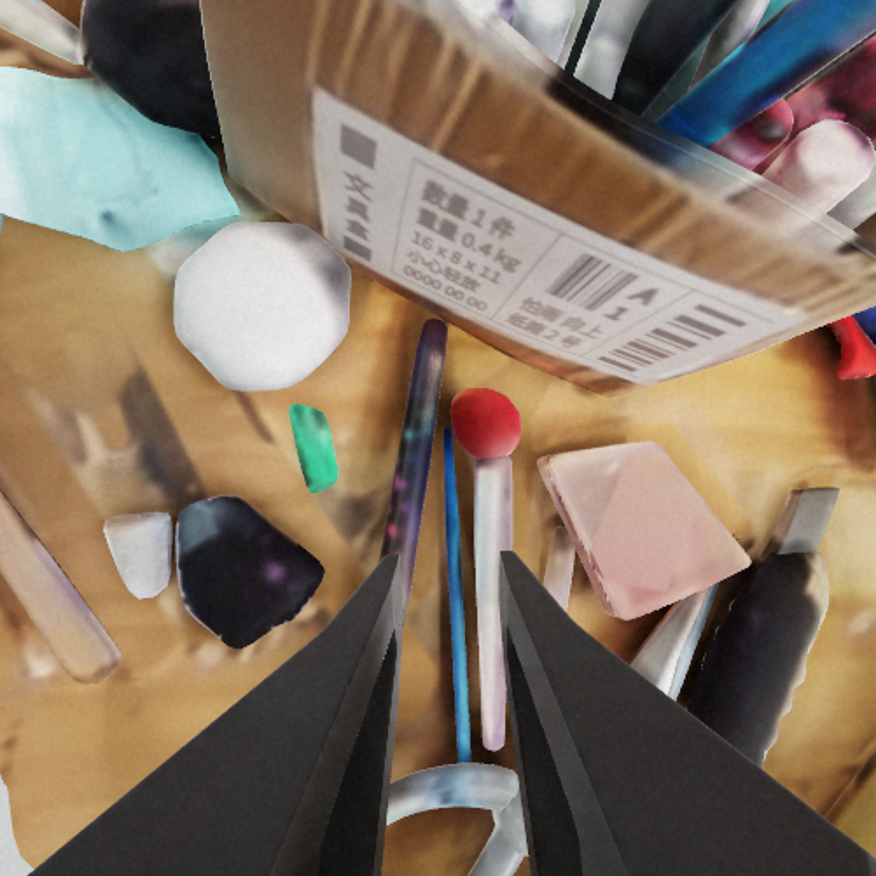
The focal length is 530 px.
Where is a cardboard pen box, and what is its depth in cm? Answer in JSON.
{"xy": [607, 257], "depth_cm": 12.7}
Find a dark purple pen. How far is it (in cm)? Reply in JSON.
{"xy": [399, 504], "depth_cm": 16.8}
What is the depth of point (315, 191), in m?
0.158
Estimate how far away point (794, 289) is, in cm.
12.1
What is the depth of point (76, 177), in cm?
17.2
